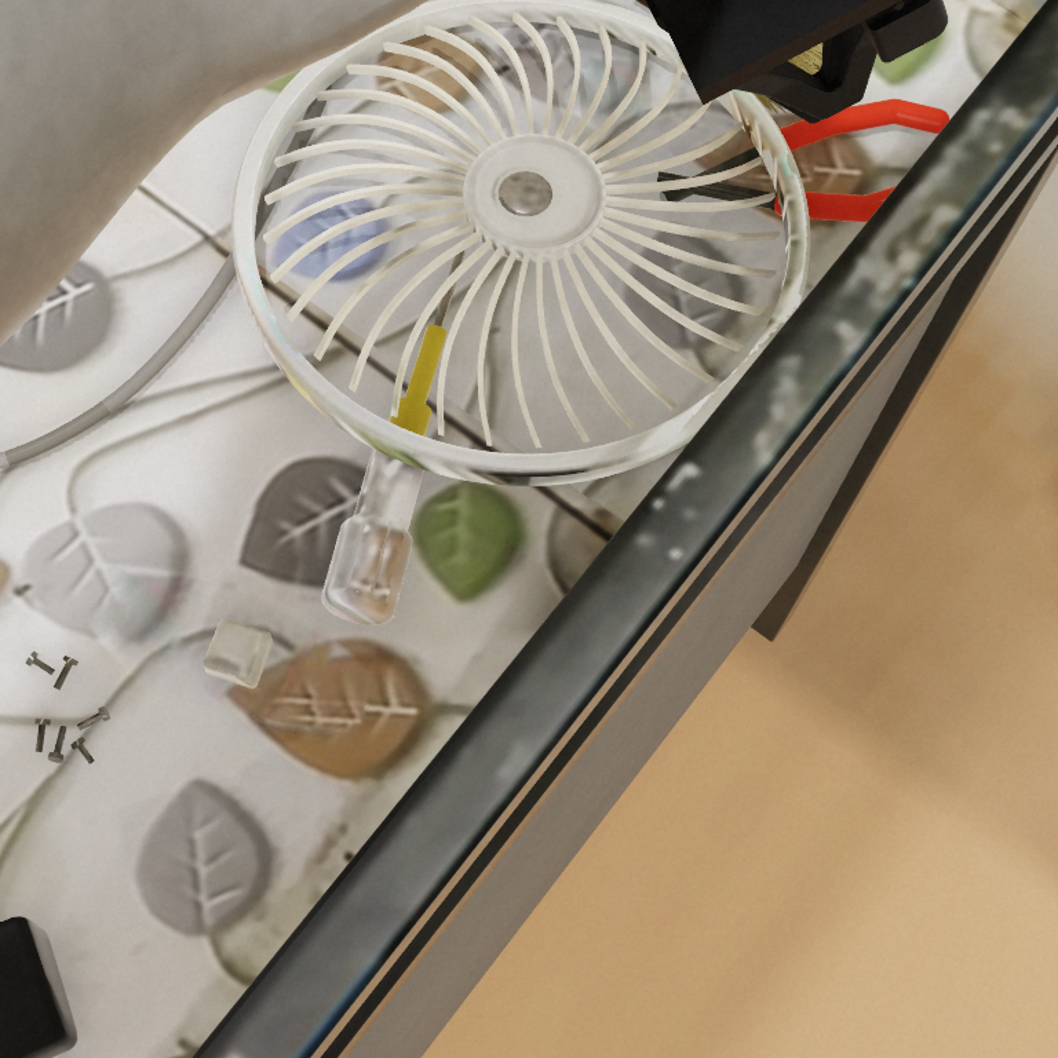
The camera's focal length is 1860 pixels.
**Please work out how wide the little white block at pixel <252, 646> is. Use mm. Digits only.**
18

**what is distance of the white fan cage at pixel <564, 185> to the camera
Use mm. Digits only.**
611

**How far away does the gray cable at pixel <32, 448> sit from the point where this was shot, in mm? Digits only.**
601

